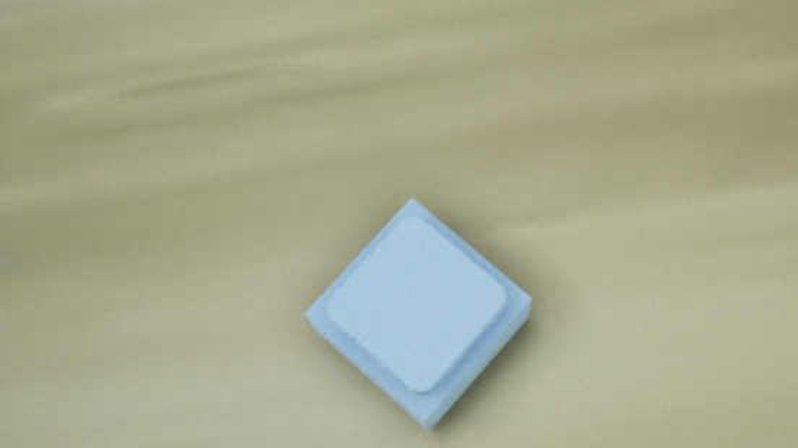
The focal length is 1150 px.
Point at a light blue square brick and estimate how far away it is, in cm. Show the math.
Position in the image: (444, 338)
Edge pixels: (357, 255), (484, 368)
Apparent size = √((484 − 357)² + (368 − 255)²) = 170 px
Actual size ≈ 3.4 cm
Depth = focal length × actual size / apparent size = 1150 × 3.4 / 170 = 23.0 cm
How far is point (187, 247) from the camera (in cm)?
24.9
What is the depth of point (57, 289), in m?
0.247
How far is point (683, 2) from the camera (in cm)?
26.3
